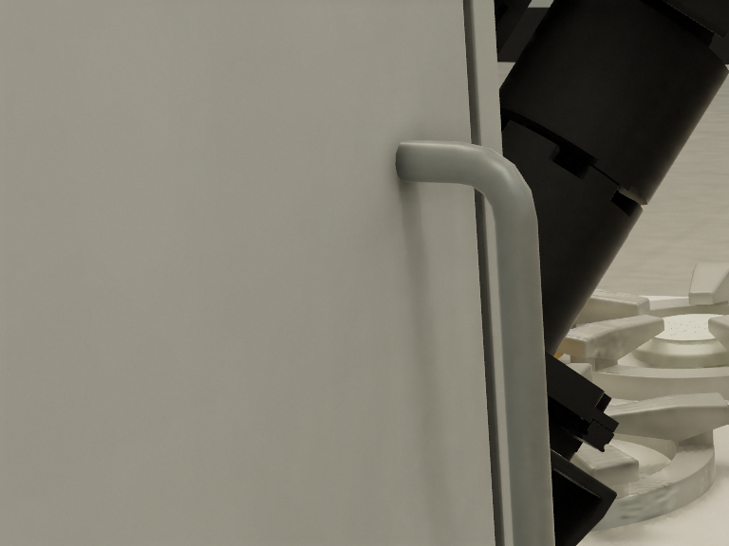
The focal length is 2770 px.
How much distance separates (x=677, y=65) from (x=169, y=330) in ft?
1.12

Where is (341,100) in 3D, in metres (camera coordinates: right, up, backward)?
(-0.005, 0.035, -0.568)

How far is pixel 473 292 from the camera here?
2.065 ft

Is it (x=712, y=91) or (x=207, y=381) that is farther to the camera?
(x=712, y=91)

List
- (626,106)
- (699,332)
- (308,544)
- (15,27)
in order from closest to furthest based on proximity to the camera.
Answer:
(15,27), (308,544), (626,106), (699,332)

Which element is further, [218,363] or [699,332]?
[699,332]

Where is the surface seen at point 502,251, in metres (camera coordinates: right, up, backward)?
(0.029, 0.005, -0.585)

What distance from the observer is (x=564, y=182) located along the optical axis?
2.668 ft

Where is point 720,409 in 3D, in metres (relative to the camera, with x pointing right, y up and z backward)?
(0.128, -0.049, -0.996)

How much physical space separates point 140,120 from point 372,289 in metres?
0.10

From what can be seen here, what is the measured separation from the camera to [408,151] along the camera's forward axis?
23.24 inches

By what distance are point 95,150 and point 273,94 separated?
0.07 metres

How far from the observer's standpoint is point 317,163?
56.0 cm

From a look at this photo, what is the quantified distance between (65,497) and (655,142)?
374mm

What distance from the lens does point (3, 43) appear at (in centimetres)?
46.0

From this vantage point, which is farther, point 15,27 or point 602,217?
point 602,217

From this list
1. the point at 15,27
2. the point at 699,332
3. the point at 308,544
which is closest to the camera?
the point at 15,27

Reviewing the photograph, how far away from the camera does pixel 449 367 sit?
0.62m

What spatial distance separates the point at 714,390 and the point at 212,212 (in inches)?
23.27

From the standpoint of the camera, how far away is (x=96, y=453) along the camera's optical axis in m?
0.49

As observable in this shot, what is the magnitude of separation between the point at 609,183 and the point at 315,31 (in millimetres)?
274

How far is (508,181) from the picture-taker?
1.908 feet

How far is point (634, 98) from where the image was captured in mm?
816
